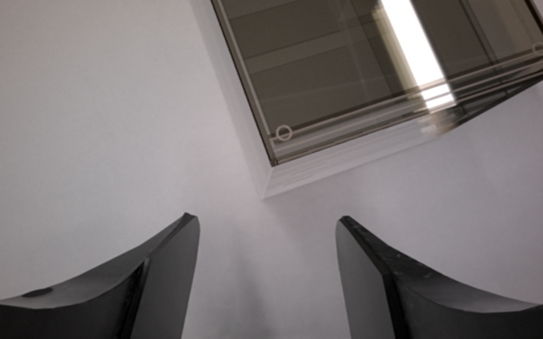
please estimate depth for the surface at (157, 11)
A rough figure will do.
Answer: Roughly 26 centimetres
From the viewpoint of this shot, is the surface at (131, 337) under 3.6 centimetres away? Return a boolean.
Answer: False
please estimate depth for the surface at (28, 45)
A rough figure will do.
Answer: Roughly 25 centimetres
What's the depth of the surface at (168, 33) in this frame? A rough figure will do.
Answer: Roughly 25 centimetres
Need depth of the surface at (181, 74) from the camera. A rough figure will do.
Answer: Roughly 25 centimetres
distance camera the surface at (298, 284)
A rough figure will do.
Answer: Roughly 23 centimetres
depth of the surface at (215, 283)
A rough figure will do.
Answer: Roughly 22 centimetres
